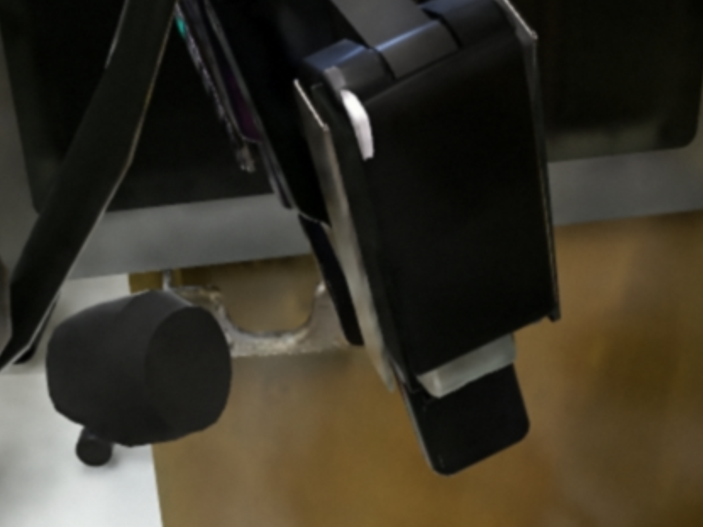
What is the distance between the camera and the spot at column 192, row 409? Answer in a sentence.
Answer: The spot at column 192, row 409 sits 0.124 meters from the camera.
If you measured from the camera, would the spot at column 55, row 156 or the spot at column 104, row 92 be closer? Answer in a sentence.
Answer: For the spot at column 55, row 156 versus the spot at column 104, row 92, closer to the camera is the spot at column 104, row 92.
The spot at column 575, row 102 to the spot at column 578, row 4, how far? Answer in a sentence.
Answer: The real-world distance between the spot at column 575, row 102 and the spot at column 578, row 4 is approximately 0.030 meters.
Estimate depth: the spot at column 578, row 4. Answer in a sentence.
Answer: The distance from the camera to the spot at column 578, row 4 comes out to 0.334 meters.
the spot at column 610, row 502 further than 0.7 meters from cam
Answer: Nope
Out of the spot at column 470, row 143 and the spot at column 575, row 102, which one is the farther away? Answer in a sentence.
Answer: Of the spot at column 470, row 143 and the spot at column 575, row 102, the one farther from the camera is the spot at column 575, row 102.
